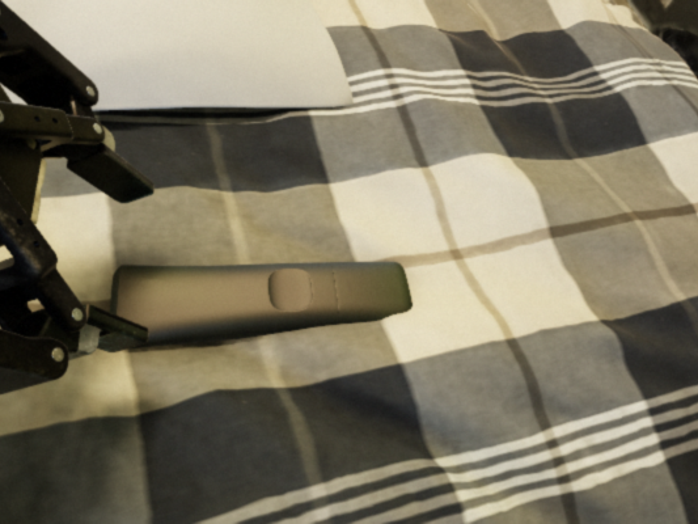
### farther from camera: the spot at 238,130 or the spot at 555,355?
The spot at 238,130

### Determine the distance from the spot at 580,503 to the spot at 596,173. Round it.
About 26cm

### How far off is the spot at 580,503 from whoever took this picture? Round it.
About 30cm

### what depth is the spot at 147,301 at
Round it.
About 29cm

